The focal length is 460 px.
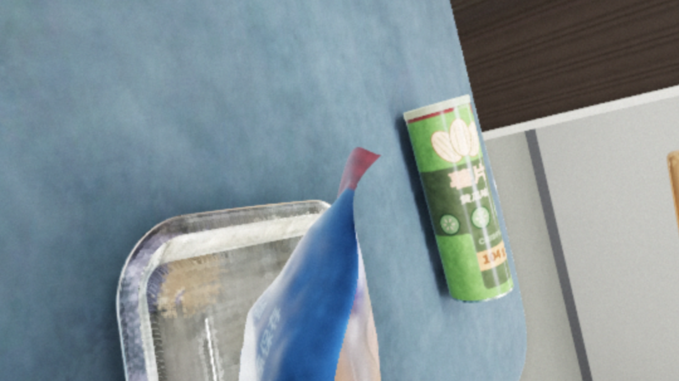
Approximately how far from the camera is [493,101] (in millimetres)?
1281

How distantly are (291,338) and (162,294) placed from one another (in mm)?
125

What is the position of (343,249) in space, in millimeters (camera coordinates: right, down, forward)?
(1, 18, 137)

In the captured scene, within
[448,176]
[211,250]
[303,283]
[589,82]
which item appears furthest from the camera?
[589,82]

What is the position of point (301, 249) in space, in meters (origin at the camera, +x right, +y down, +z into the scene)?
(-0.014, 0.022, 0.171)

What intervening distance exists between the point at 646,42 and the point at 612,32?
0.074 metres

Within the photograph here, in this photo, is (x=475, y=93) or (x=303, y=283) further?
(x=475, y=93)

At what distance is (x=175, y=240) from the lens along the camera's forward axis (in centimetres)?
22.9

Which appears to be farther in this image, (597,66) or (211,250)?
(597,66)

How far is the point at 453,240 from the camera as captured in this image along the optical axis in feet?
1.534

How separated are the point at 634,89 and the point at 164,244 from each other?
1.240 metres

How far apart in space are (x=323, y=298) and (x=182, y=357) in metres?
0.139

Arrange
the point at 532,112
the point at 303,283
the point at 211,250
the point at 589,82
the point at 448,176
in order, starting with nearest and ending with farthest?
the point at 303,283, the point at 211,250, the point at 448,176, the point at 589,82, the point at 532,112

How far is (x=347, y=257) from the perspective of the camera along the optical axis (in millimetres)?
135

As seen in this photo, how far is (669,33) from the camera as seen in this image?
1029 millimetres

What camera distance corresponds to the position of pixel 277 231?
0.984 feet

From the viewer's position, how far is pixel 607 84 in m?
1.151

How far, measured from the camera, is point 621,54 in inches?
42.92

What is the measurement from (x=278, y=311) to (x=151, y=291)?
104 mm

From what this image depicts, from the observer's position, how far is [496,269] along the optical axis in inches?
18.35

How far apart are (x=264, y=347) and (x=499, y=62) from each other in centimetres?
119.2

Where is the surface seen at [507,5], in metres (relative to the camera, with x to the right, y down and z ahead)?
(0.386, -0.425, 1.094)
